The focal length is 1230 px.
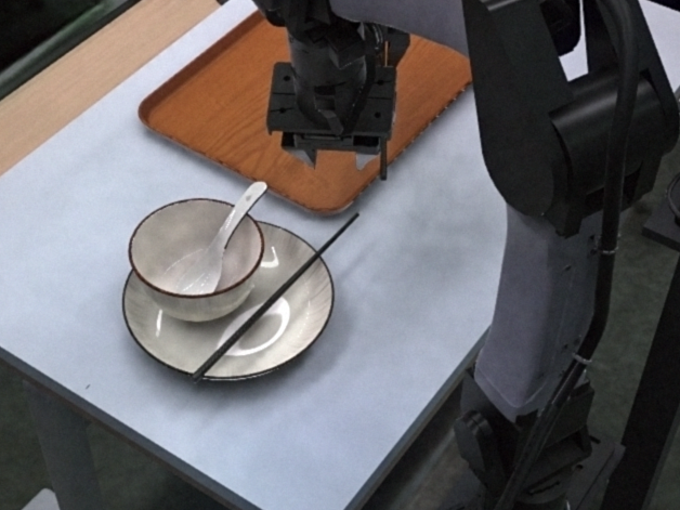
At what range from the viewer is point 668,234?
45.84 inches

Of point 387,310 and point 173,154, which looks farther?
point 173,154

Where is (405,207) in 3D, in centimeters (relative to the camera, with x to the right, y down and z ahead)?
(6.4, -4.6, 119.9)

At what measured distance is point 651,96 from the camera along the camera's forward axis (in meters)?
0.674

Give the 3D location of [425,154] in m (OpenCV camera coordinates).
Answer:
(0.086, -0.102, 1.251)

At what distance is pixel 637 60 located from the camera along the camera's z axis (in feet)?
1.950

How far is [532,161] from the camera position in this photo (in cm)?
65.9

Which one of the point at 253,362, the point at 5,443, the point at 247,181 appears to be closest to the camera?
the point at 253,362

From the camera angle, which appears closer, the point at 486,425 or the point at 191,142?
the point at 486,425

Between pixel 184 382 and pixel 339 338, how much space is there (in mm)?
142

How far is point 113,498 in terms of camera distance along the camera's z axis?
1.700 meters

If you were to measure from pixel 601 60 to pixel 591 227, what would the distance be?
3.76 inches

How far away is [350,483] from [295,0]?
15.26 inches

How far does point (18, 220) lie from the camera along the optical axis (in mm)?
1181

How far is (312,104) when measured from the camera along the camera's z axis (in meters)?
0.952

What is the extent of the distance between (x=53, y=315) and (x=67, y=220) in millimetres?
120

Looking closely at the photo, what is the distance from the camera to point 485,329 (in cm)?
109.5
